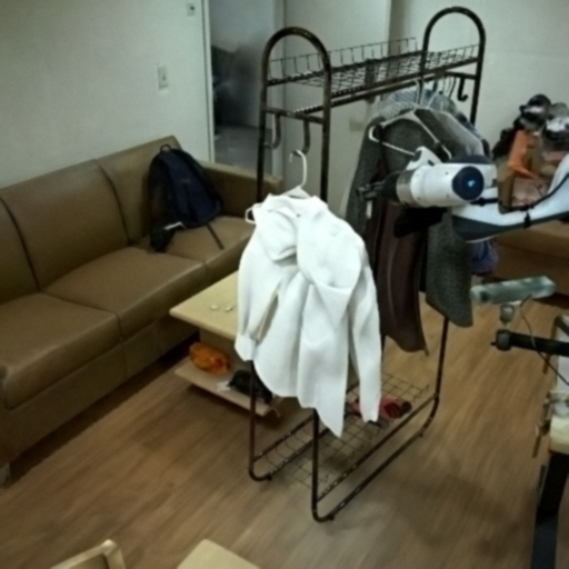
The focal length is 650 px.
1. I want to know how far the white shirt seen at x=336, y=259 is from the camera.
1.65 meters
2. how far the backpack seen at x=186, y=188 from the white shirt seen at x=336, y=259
1.94 meters
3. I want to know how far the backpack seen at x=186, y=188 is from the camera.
3.43 meters
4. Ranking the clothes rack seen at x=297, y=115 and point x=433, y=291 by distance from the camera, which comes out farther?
point x=433, y=291
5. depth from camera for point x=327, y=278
1.69 meters
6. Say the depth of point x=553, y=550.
2.09 meters
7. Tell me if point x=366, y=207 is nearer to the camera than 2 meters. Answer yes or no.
no
